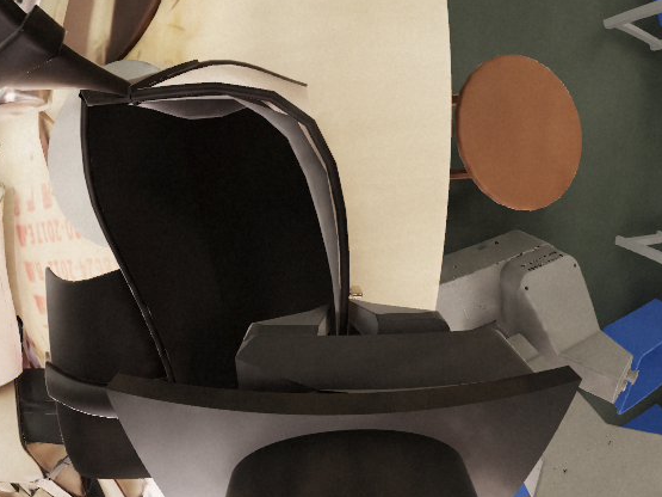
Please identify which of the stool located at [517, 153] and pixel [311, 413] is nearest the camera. pixel [311, 413]
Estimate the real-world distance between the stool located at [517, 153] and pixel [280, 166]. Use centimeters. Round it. 52 centimeters
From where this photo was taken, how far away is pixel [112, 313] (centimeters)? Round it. 11 centimeters
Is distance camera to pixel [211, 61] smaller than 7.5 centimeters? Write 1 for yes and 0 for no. 0
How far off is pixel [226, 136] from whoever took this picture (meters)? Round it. 0.21 meters
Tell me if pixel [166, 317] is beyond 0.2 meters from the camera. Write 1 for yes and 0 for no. 0
